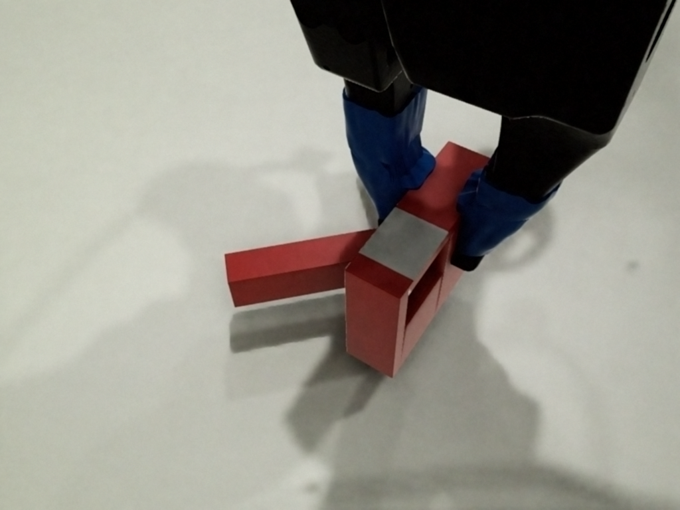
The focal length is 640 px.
Prompt: How far back from the lens is the spot at pixel column 306, row 155?
A) 10 in
B) 18 in
Response: A)

Prompt: Report the point-to-point distance between the spot at pixel column 306, row 155 and the spot at pixel column 557, row 287.
A) 4 in
B) 6 in
Response: A)

Prompt: Straight-line distance, the spot at pixel column 609, row 294 to the spot at pixel column 481, row 354? No need to be exact.
Response: 2 in

Prompt: Depth-wise, how much farther is the spot at pixel column 609, row 294 than the spot at pixel column 508, row 70?
A) 2 in
B) 1 in
C) 4 in
Response: C)

Prompt: Between the spot at pixel column 159, row 176 and the spot at pixel column 420, row 363, what's the distance?
A) 10 in
B) 5 in
Response: B)

